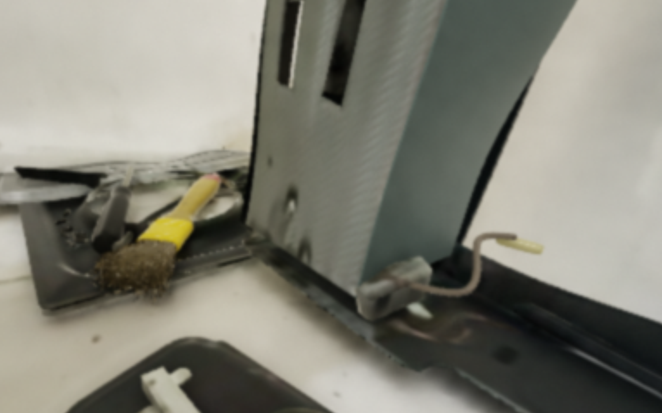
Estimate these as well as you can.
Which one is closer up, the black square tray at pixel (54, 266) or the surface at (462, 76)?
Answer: It looks like the surface at (462, 76) is nearer.
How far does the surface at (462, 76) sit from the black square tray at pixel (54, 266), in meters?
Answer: I get 0.220 meters.
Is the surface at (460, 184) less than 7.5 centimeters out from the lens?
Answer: no
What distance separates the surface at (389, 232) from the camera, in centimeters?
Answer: 15.8 centimeters.
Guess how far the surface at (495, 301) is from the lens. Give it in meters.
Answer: Approximately 0.211 meters.
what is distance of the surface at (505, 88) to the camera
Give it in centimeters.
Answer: Maybe 16.7 centimeters.
